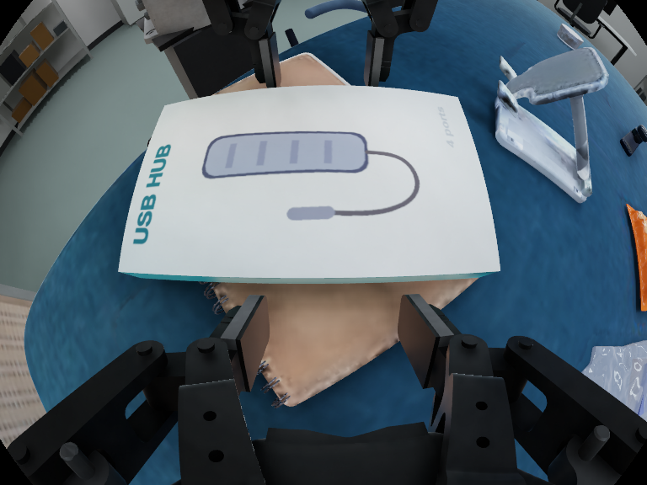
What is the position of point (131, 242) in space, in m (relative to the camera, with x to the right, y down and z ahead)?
(-0.101, 0.000, 0.111)

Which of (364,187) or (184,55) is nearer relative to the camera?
(364,187)

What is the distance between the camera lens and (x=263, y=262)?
4.24 inches

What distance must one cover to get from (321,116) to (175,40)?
270 mm

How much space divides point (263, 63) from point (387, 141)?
0.291 ft

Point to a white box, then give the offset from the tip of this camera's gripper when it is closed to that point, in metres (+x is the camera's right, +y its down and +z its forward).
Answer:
[350, 176], offset (0.008, -0.063, 0.011)

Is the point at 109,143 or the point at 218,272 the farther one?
the point at 109,143

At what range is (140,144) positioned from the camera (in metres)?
1.080

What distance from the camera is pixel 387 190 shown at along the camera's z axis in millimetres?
116

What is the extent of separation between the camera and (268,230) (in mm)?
111

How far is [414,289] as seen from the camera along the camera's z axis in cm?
12.4

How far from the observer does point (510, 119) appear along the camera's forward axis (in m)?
0.162

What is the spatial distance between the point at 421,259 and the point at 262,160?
0.088 meters

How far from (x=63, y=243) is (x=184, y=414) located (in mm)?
1676

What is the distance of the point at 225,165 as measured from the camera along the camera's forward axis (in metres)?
0.121

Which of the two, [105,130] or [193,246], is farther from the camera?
[105,130]

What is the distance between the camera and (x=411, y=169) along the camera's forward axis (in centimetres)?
11.9

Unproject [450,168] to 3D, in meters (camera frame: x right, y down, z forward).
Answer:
(0.065, -0.038, 0.120)
